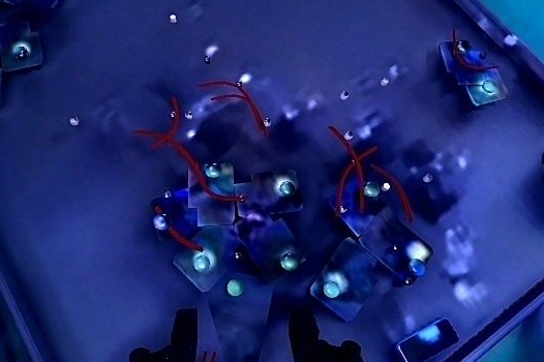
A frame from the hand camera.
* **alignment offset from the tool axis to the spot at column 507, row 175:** Right: 0.152 m, up: 0.047 m.
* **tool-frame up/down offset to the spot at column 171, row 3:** Up: 0.141 m.
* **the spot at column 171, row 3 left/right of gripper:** Left.
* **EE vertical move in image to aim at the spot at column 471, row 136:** Up.
